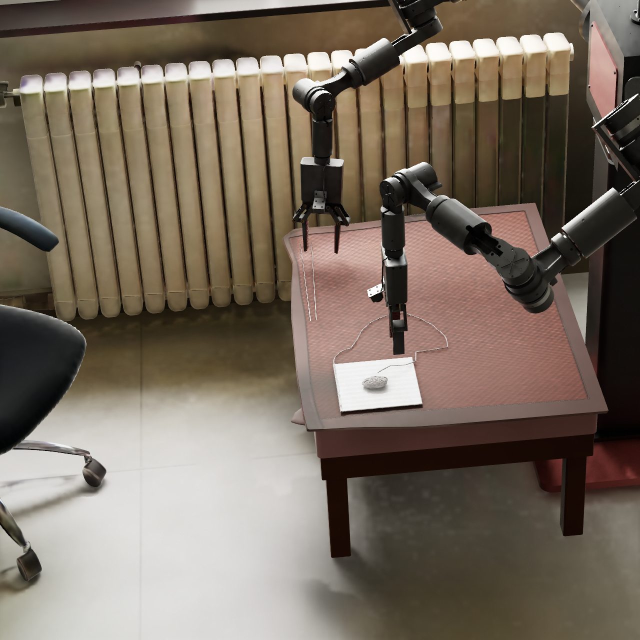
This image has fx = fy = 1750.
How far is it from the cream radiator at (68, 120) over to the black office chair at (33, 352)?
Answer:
65 centimeters
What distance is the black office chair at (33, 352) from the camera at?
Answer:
386 centimeters
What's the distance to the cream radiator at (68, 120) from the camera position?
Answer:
420 centimeters
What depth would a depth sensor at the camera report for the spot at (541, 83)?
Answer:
424 centimeters
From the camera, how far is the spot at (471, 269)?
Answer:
406 centimeters
